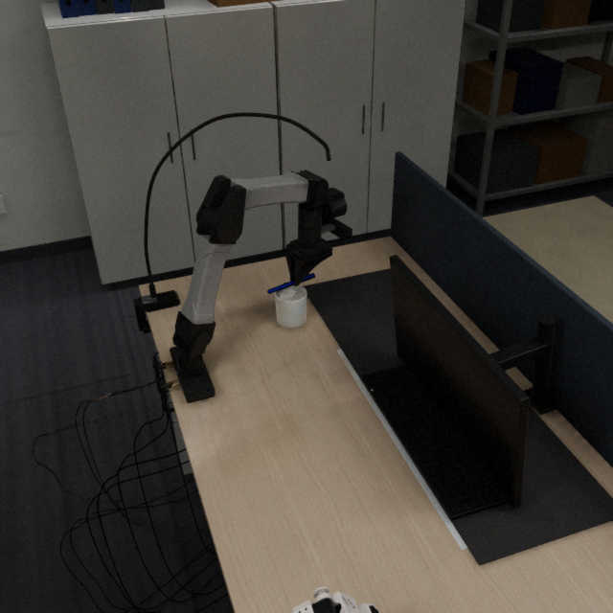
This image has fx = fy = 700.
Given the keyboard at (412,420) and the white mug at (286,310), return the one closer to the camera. The keyboard is nearer the lens.
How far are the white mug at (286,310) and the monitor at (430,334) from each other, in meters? About 0.47m, straight-line.
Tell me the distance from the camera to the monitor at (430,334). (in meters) The monitor at (430,334) sits about 1.44m away.
